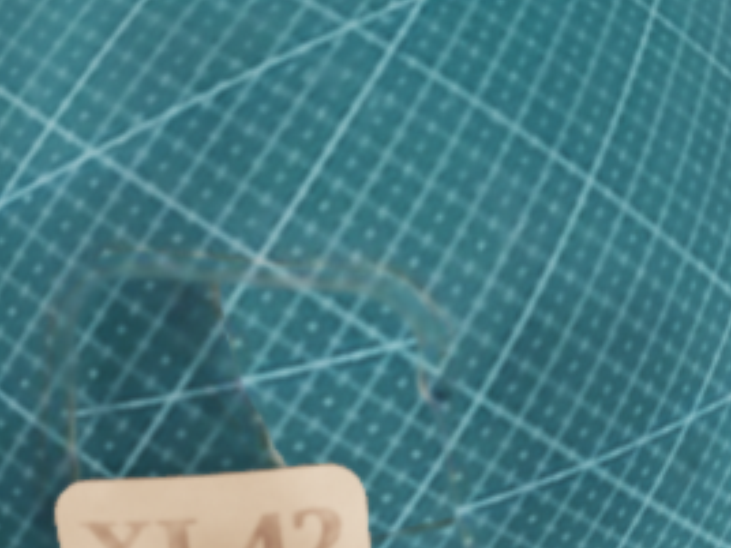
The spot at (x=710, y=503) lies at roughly 12.2cm from the camera.
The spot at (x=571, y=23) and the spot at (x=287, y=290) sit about 8.7cm from each other.
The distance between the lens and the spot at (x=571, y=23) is 12.4cm.
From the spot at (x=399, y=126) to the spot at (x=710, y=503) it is 11.4cm.
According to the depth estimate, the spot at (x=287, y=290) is 11.0cm from the camera.
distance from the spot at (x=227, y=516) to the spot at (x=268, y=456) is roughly 1.4cm
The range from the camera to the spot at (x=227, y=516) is 10.4cm.
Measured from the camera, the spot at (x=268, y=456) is 10.7cm away.
